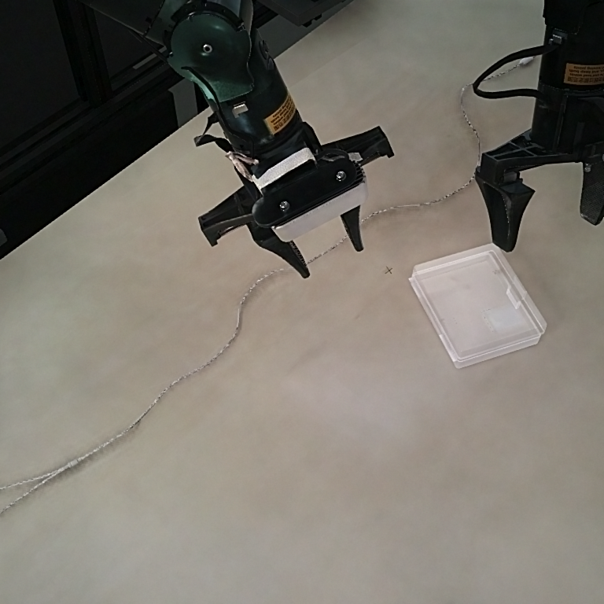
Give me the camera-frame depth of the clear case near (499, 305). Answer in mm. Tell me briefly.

Roughly 811 millimetres.

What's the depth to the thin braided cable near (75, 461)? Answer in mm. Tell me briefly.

It's about 739 millimetres away.

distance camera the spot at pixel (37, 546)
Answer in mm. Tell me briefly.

It's roughly 707 millimetres from the lens.

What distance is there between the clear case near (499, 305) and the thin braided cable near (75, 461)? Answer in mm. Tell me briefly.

Best guess: 408 millimetres.

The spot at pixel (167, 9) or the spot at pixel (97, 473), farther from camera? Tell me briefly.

I think the spot at pixel (97, 473).

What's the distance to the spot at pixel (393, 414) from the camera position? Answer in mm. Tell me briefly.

It's roughly 777 millimetres from the lens.

